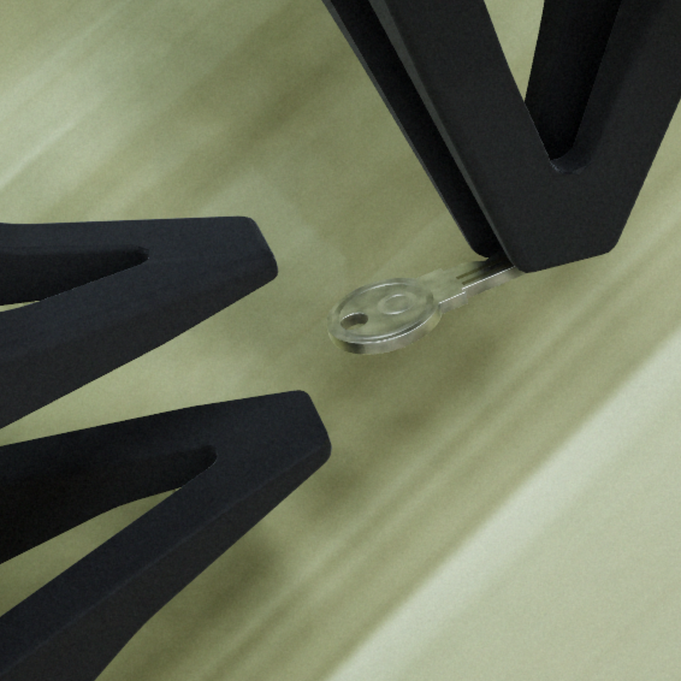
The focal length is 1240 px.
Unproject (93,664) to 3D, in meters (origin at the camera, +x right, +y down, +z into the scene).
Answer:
(-0.030, 0.040, 0.152)

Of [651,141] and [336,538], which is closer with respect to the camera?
[651,141]

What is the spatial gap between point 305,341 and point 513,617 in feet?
0.218

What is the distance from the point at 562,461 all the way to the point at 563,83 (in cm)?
8.3

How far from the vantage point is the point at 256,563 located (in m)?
0.228

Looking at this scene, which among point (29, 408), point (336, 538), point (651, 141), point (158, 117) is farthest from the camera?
point (158, 117)

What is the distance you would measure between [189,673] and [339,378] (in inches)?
2.41

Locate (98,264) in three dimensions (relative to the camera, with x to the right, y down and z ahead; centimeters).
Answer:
(-3.1, -1.0, 15.9)

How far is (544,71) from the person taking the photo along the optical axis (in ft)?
0.551

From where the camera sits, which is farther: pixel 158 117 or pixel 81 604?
pixel 158 117

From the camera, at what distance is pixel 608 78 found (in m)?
0.157

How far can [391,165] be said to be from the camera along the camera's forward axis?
257 millimetres

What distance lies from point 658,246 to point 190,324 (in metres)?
0.123

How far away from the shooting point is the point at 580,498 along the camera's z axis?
0.733ft

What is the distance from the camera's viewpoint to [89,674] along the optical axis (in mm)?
152

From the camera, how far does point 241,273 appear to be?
150mm

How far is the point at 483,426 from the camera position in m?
0.232
